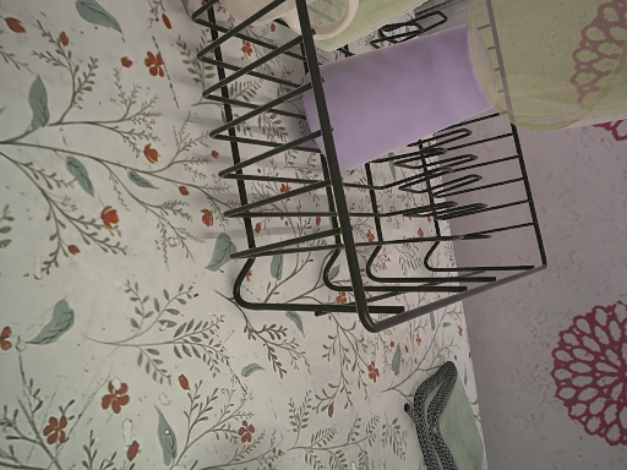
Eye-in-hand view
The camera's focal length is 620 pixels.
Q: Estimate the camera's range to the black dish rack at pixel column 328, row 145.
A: 303 millimetres
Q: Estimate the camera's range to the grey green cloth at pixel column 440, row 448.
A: 600 millimetres
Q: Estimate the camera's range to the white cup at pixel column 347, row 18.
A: 434 millimetres
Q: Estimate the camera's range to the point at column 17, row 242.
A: 285 millimetres
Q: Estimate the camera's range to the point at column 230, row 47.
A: 457 millimetres
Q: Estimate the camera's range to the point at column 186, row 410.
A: 352 millimetres
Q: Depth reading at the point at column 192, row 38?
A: 422 millimetres
